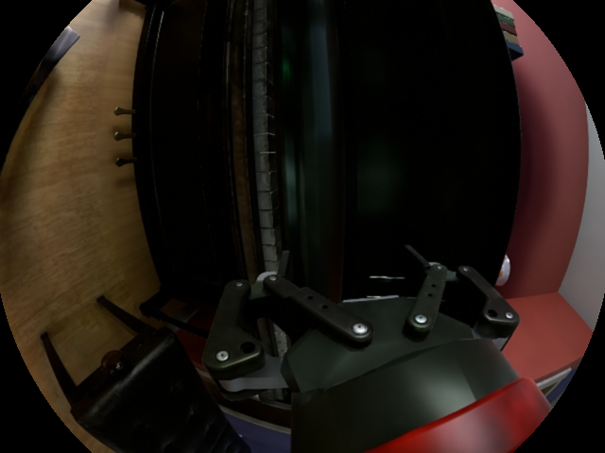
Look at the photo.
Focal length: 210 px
The black bench at pixel (x=163, y=408) sits 28 cm from the camera.
The surface at (x=126, y=243) sits 66 cm from the camera.
The white key at pixel (x=264, y=69) sits 21 cm from the camera.
The surface at (x=417, y=53) sits 36 cm from the camera.
The surface at (x=126, y=300) sits 64 cm from the camera.
The surface at (x=174, y=241) sits 73 cm from the camera.
